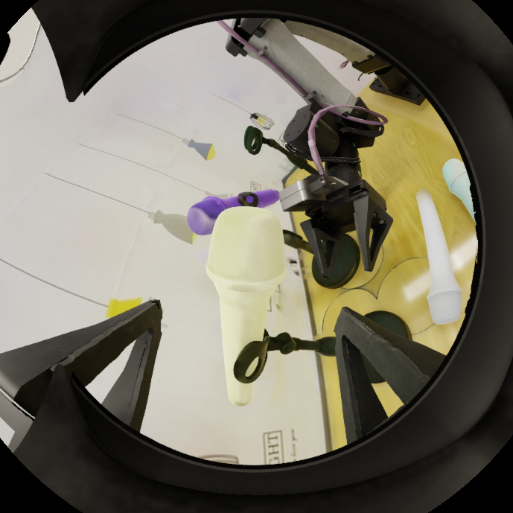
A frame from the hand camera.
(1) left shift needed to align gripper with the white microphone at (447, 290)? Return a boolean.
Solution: False
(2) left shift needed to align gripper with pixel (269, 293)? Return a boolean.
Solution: False
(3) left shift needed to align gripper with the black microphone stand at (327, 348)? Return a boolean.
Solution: False
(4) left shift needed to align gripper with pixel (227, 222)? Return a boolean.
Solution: True
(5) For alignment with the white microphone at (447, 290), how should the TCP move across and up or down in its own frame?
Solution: Right 23 centimetres, then down 6 centimetres.
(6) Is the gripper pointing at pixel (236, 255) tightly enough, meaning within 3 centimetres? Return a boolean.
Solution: True
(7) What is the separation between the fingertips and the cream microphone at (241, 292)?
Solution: Roughly 3 centimetres.
